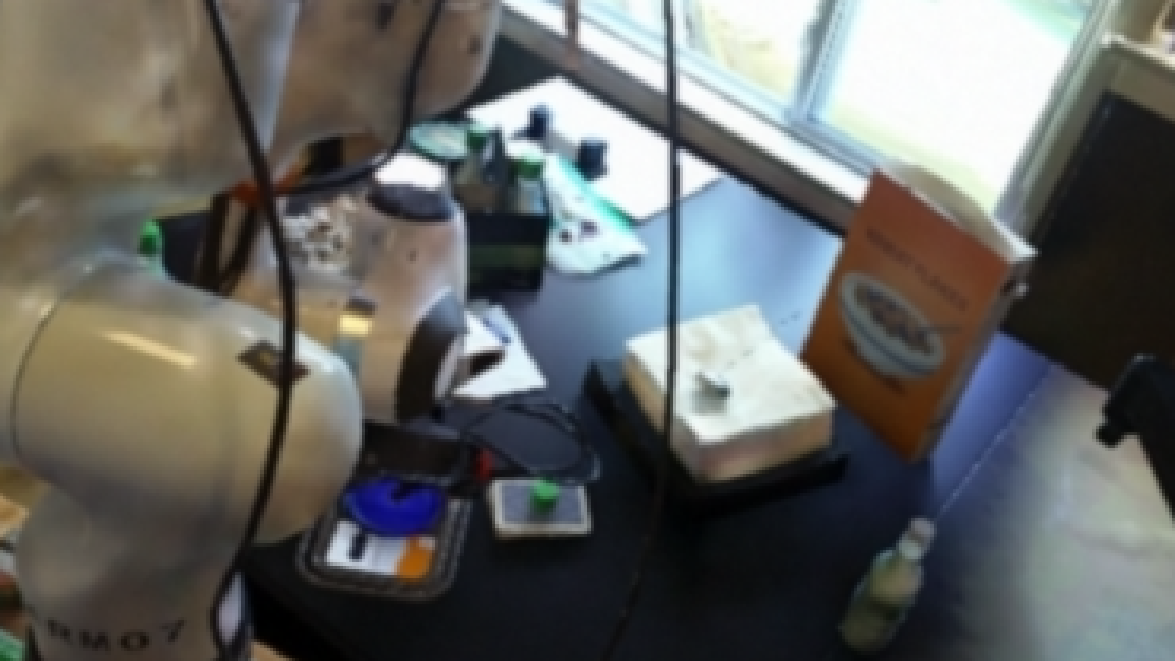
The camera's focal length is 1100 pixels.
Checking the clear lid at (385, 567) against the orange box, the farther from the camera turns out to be the orange box.
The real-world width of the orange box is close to 8.0 inches.
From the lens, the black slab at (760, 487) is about 45.2 inches away.
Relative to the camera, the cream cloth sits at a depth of 46.7 inches.
